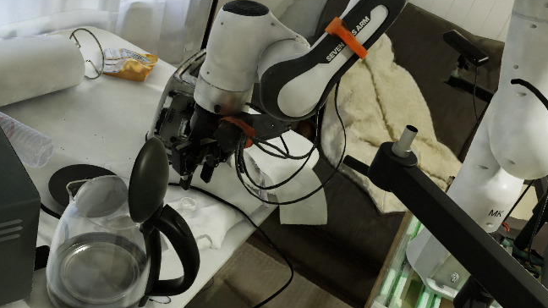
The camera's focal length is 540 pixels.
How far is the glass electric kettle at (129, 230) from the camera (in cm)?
77.1
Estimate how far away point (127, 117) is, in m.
1.258
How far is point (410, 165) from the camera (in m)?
0.466
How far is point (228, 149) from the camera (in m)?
0.845
